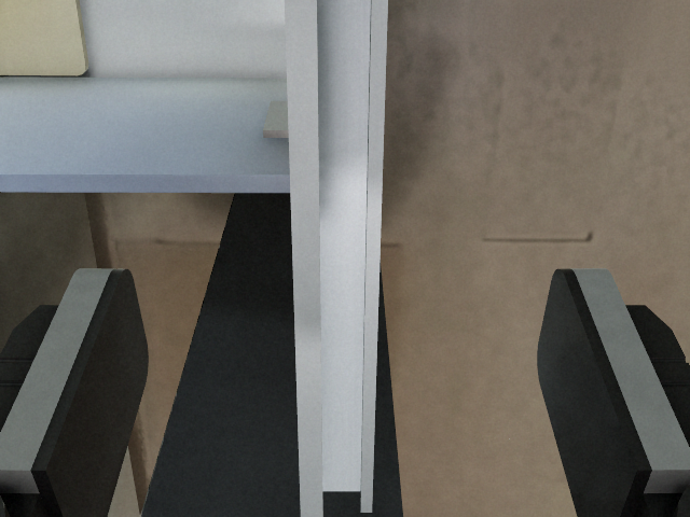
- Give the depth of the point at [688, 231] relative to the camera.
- 1079 mm.
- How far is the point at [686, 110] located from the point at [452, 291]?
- 391 mm.
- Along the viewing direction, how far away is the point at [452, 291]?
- 1126 mm.
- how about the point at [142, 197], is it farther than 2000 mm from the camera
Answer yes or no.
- No.
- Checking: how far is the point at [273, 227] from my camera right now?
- 681 mm.
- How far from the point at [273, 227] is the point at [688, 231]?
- 672 mm.
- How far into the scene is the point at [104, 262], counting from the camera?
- 1100 mm.
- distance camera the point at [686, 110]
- 995 mm.
